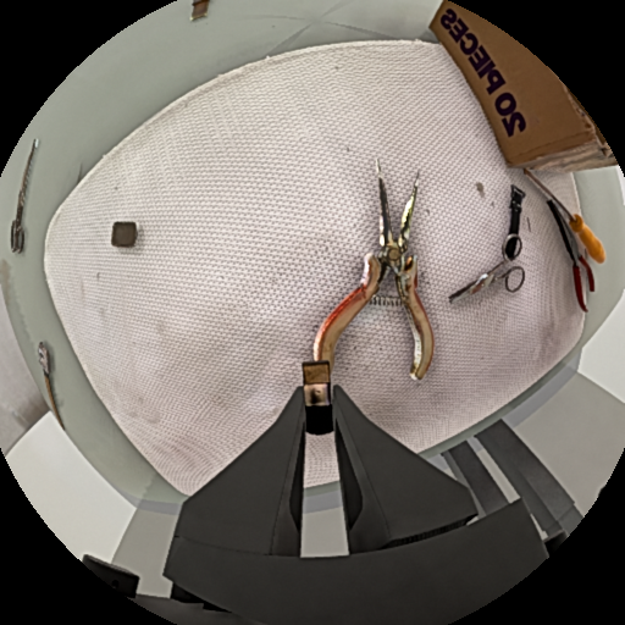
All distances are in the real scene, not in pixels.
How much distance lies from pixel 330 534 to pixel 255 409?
181.6 centimetres

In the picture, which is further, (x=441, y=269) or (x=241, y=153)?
(x=441, y=269)

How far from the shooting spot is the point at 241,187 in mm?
125

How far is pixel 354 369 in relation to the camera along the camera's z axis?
0.16 meters

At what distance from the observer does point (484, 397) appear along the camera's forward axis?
0.17 metres

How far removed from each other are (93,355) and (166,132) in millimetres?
207

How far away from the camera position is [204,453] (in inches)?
7.22

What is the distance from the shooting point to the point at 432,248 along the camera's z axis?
5.43 inches

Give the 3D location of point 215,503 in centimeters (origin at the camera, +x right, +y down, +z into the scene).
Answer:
(-1.8, 3.6, 3.1)

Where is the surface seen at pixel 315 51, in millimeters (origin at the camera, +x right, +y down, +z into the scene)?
(2, -191, 95)

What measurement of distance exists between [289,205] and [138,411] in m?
0.23

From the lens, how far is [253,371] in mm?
158

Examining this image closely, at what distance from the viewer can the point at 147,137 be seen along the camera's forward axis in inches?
4.26

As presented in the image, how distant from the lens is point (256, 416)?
170mm

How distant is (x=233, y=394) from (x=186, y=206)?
13.8cm

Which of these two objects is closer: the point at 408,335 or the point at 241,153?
the point at 241,153
